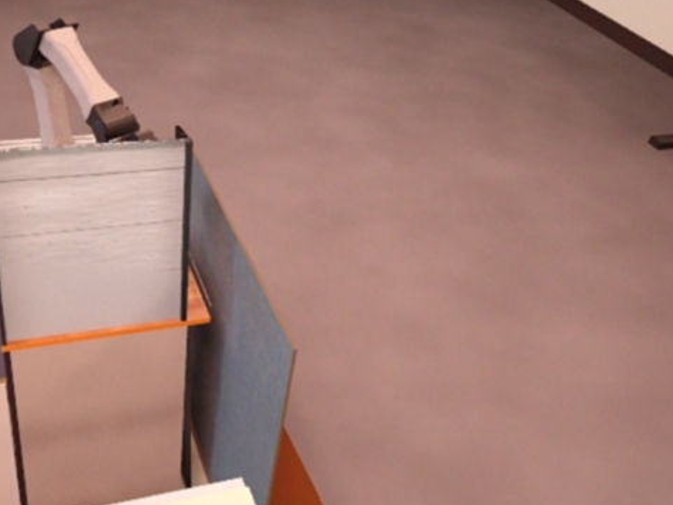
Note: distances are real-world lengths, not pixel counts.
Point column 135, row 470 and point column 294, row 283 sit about 0.95 meters from each other.
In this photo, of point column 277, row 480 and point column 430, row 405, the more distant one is point column 430, row 405.
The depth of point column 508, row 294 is 2.73 meters.
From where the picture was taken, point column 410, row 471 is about 2.06 meters away.
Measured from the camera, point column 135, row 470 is 1.81 meters away.
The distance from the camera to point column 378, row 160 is 3.35 meters.
